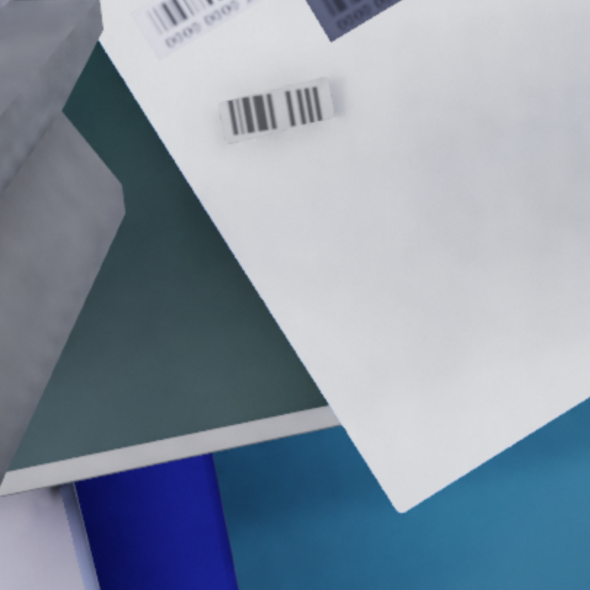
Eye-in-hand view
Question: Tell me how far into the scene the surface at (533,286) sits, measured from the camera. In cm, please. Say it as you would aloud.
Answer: Twenty-two centimetres.

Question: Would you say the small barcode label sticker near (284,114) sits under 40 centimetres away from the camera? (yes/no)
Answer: Yes.

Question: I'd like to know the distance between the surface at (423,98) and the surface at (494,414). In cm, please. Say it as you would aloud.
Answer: Five centimetres.

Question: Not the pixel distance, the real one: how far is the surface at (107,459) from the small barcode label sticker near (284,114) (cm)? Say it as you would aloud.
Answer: Six centimetres.

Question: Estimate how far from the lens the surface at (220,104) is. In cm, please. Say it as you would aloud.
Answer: Twenty-one centimetres.

